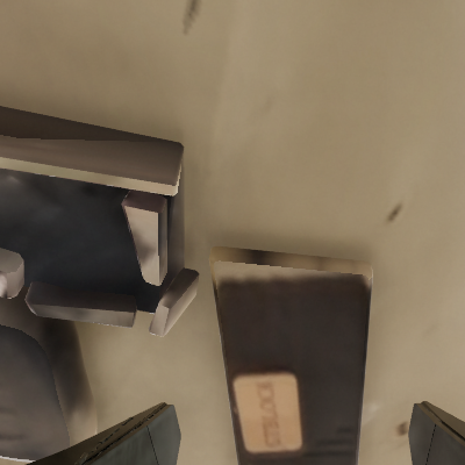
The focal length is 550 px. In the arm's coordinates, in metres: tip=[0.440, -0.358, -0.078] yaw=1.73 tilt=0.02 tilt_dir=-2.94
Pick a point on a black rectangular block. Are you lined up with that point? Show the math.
Black rectangular block: pixel (284, 372)
Spot straight below the gripper: (293, 350)
Gap right in the picture ≈ -0.003 m
Gap up in the picture ≈ -0.008 m
Picture right, in the arm's axes = (cos(yaw), sin(yaw)) = (cos(1.73), sin(1.73)) = (-0.159, 0.987)
Picture up, in the arm's axes = (-sin(yaw), cos(yaw)) = (-0.987, -0.159)
Move = gap right × picture right + gap up × picture up = -0.003 × (-0.159, 0.987) + (-0.008) × (-0.987, -0.159) = (0.008, -0.002) m
Target = tip + move = (0.440, -0.358) + (0.008, -0.002) = (0.448, -0.360) m
Length of the move = √(0.008² + (-0.002)²) = 0.008 m
Lined up (within 0.02 m)? 0.008 < 0.02, so yes
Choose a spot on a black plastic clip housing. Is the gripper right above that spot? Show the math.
Black plastic clip housing: pixel (64, 200)
Spot straight below the gripper: (293, 350)
Gap right in the picture ≈ -0.038 m
Gap up in the picture ≈ 0.044 m
Picture right, in the arm's axes = (cos(yaw), sin(yaw)) = (cos(1.73), sin(1.73)) = (-0.159, 0.987)
Picture up, in the arm's axes = (-sin(yaw), cos(yaw)) = (-0.987, -0.159)
Move = gap right × picture right + gap up × picture up = -0.038 × (-0.159, 0.987) + 0.044 × (-0.987, -0.159) = (-0.037, -0.045) m
Target = tip + move = (0.440, -0.358) + (-0.037, -0.045) = (0.403, -0.403) m
Length of the move = √((-0.037)² + (-0.045)²) = 0.058 m
Lined up (within 0.02 m)? 0.058 ≥ 0.02, so no
